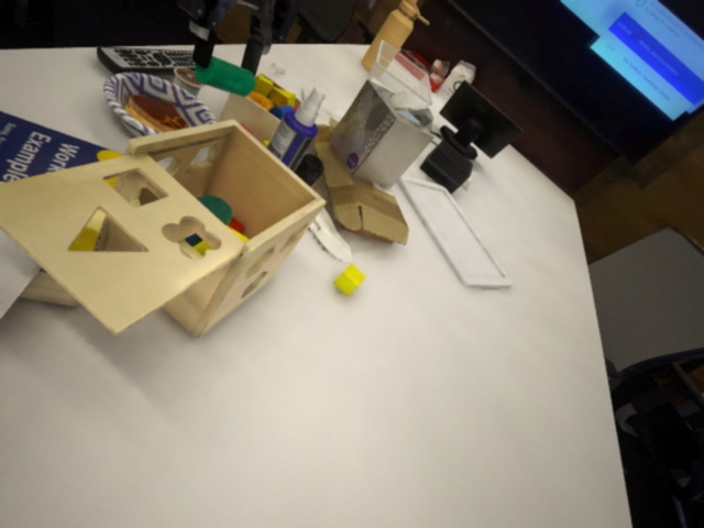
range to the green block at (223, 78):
0.43 m
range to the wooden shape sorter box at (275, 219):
0.47 m
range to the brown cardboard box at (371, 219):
0.67 m
